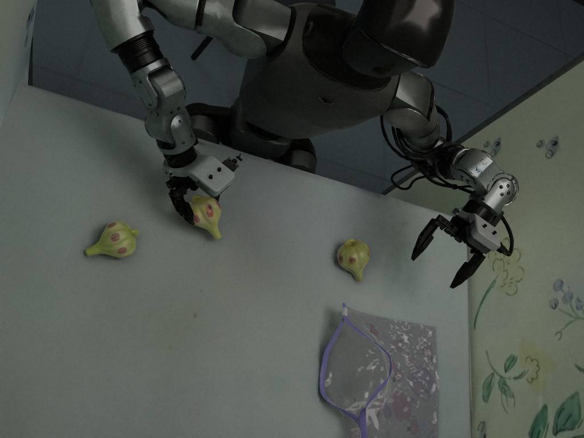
The picture puts the clear zipper bag at (x=405, y=357) at a depth of 1.040 meters.
Relative to the camera, pixel (x=372, y=9) sits at a depth of 0.619 meters.
Between pixel (x=444, y=20) and the garlic bulb at (x=210, y=215), the more distant from the lens is the garlic bulb at (x=210, y=215).
Pixel (x=217, y=206) lies at roughly 0.905 meters from the camera.
Looking through the camera, pixel (x=327, y=61) is about 0.763 meters away.
The depth of pixel (x=357, y=57) is 0.691 meters.
